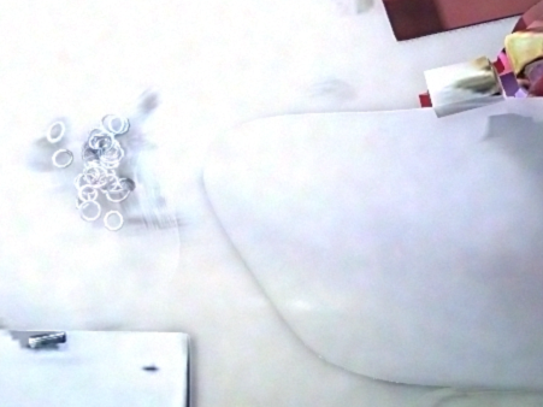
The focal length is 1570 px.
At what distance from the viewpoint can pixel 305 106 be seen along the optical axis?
128.3 centimetres

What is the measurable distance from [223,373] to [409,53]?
0.977 feet

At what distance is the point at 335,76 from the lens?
1.28 m

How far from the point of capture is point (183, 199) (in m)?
1.28

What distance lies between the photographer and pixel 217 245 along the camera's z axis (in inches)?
49.66

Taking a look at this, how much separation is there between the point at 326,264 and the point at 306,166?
8.9cm

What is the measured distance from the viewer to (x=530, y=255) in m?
1.11

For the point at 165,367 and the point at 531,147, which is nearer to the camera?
the point at 531,147

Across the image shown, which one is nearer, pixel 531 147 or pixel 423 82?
pixel 531 147

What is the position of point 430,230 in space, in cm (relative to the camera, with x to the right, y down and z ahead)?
(11.3, 1.9, 113.9)

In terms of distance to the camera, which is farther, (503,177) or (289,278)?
(289,278)

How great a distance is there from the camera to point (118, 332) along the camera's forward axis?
124.7cm

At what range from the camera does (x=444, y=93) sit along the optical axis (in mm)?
1181

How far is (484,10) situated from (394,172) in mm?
173

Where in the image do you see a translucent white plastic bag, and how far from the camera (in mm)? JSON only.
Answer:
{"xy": [476, 259], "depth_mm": 1120}

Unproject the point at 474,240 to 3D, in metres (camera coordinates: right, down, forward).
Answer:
(0.142, 0.026, 1.119)

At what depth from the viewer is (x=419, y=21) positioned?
4.196 feet

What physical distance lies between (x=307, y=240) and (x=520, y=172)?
0.18 metres
